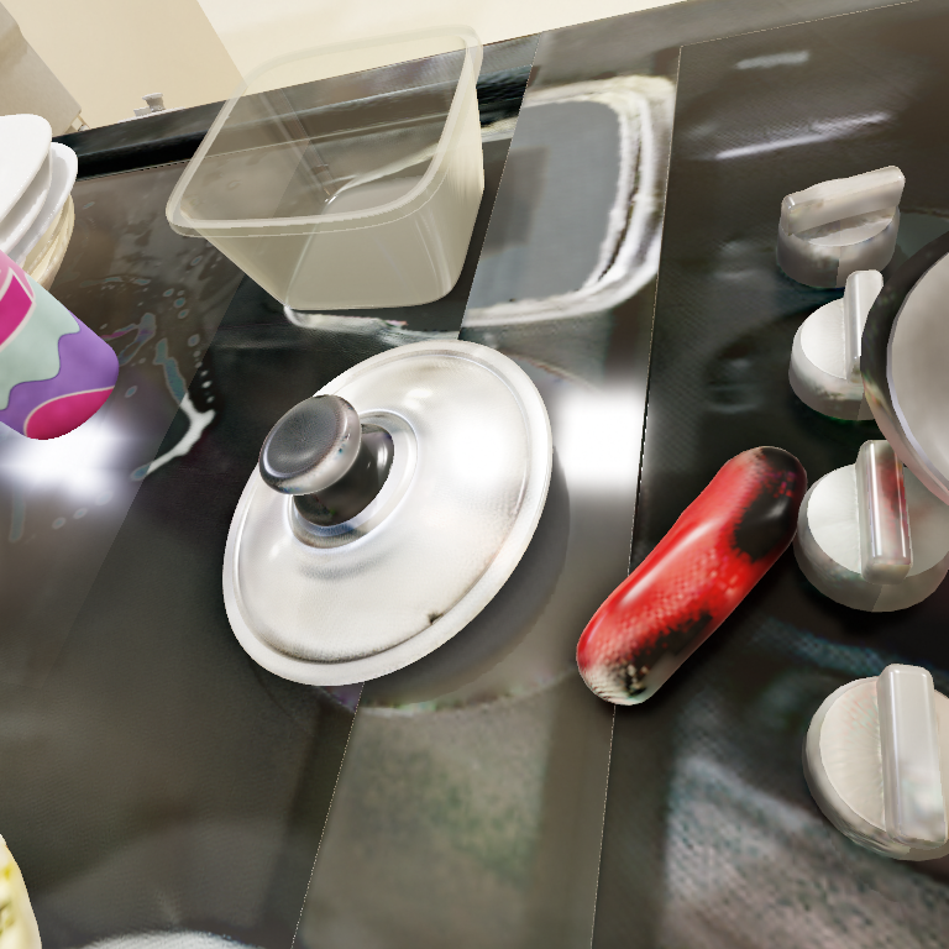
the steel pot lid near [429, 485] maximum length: 15.2 centimeters
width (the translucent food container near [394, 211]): 15.1 centimeters
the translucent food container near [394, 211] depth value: 28.1 centimeters
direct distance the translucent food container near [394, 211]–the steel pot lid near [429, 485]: 12.2 centimeters
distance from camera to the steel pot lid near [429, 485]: 23.8 centimeters
